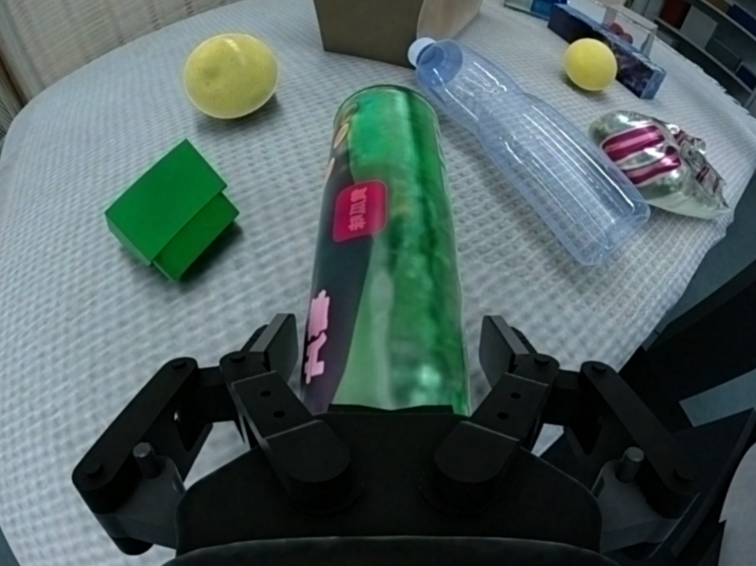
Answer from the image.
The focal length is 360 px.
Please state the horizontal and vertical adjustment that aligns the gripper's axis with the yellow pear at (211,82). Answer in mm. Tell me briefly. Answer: It's 128mm to the left and 142mm up.
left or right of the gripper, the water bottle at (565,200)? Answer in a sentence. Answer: In this image, the water bottle at (565,200) sits on the gripper's right.
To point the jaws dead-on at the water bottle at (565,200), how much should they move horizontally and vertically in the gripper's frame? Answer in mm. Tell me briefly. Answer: The gripper should go 98mm to the right and 57mm up.
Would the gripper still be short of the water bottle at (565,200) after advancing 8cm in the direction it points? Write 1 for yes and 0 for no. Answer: 0
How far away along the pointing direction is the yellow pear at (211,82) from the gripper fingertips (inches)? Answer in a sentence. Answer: The fingertips would draw level with the yellow pear at (211,82) after a forward move of 4.3in.
